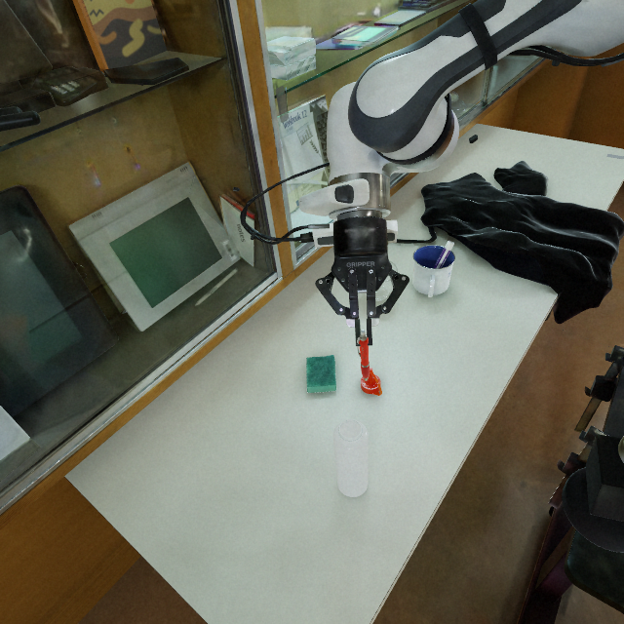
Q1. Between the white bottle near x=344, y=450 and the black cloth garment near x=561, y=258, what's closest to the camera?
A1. The white bottle.

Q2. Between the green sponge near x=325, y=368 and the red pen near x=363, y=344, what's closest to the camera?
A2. The red pen.

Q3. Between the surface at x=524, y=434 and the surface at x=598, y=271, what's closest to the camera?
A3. The surface at x=598, y=271.

